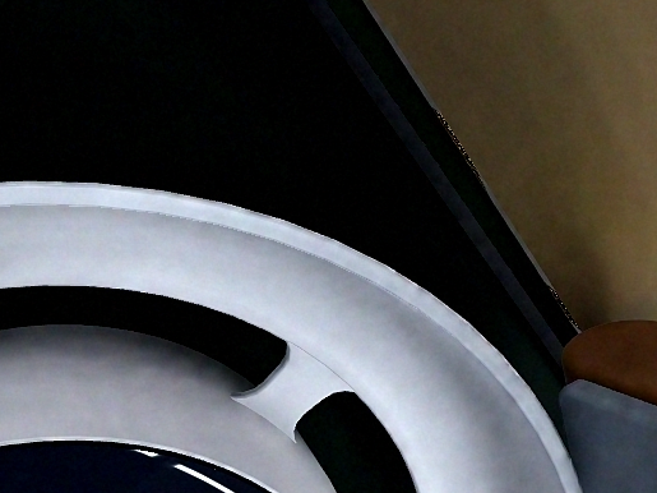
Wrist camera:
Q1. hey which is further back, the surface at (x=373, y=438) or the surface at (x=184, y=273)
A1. surface at (x=373, y=438)

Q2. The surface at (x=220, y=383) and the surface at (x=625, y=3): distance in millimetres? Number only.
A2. 71

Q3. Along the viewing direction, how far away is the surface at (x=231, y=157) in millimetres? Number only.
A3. 128

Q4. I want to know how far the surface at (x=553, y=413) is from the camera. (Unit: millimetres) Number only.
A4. 159

